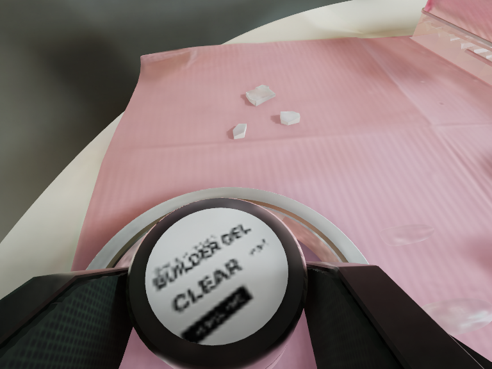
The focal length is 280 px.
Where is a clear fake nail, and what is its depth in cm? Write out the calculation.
Location: (413, 230)
Edge pixels: (381, 238), (434, 229)
Size in the image = √((434 - 381)² + (238 - 229)²) = 54 px
Actual size ≈ 2.2 cm
Depth = focal length × actual size / size in the image = 280 × 2.2 / 54 = 11.4 cm
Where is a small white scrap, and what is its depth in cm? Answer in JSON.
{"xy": [259, 93], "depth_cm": 16.8}
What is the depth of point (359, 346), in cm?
3.4
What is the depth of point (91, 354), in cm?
4.7
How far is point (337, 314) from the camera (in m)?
0.042
